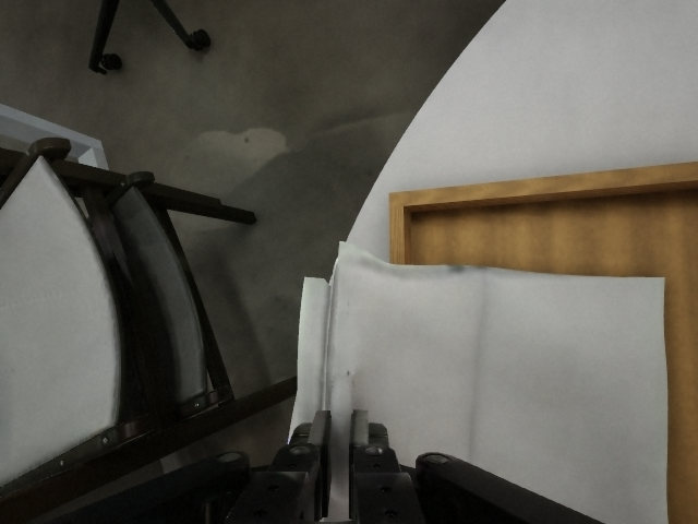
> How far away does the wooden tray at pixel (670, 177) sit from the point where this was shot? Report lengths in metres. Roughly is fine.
~0.17 metres
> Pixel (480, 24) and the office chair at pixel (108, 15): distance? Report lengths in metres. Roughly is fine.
~1.17 metres
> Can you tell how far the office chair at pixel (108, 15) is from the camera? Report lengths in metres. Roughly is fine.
~1.29 metres
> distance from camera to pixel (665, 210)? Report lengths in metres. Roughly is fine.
~0.18 metres
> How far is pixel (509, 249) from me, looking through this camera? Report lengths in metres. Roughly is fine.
~0.21 metres
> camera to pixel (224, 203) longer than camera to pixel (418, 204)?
Yes
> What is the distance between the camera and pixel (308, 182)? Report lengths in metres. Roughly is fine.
~1.12 metres
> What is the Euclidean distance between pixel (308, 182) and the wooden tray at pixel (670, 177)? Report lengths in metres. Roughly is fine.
~1.00 metres
